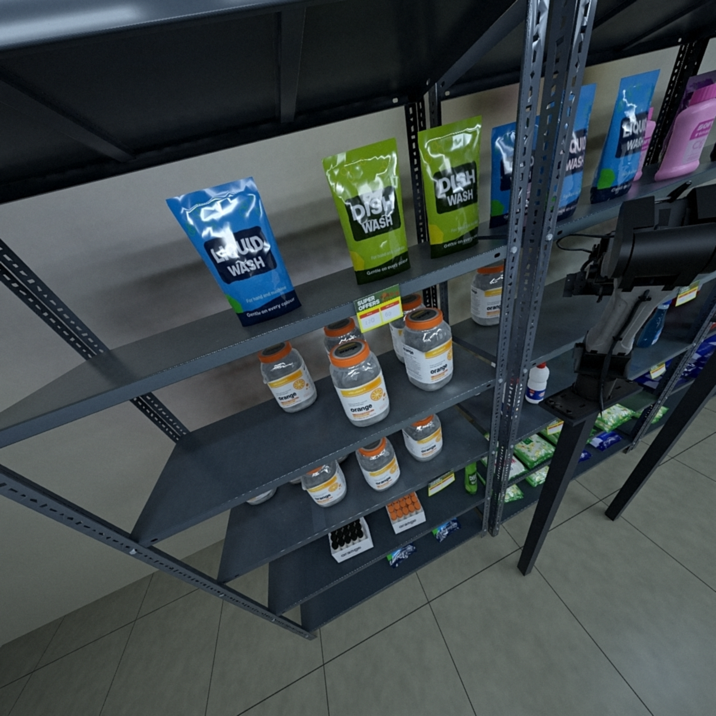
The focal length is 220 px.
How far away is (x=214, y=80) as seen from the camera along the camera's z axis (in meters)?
0.381

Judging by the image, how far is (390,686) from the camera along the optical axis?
101.8cm

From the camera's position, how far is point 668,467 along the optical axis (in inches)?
55.52

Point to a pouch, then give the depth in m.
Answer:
(443, 191), 0.482 m

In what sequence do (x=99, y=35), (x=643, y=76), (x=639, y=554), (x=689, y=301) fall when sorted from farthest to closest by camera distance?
(x=689, y=301) > (x=639, y=554) > (x=643, y=76) > (x=99, y=35)

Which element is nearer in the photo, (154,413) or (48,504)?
(48,504)

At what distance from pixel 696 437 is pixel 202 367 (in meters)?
2.831

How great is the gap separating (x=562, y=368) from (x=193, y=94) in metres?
1.627

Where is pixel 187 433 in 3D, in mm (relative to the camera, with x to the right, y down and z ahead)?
(-666, 293, 870)

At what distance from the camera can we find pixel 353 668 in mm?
1084

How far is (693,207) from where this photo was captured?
1.034 ft

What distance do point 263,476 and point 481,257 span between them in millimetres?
771

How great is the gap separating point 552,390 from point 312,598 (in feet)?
5.485

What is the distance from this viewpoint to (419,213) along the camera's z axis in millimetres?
774

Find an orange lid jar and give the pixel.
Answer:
(385,475)

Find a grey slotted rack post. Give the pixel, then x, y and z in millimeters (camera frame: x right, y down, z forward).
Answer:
(547, 85), at (345, -495, 406)

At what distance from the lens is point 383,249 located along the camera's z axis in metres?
0.484

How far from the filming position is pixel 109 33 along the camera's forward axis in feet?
0.772

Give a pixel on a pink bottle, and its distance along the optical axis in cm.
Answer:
[703,99], 55.4 cm

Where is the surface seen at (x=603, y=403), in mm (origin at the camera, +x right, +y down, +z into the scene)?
(565, 104, 513)

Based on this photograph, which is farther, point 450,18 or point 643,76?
point 643,76
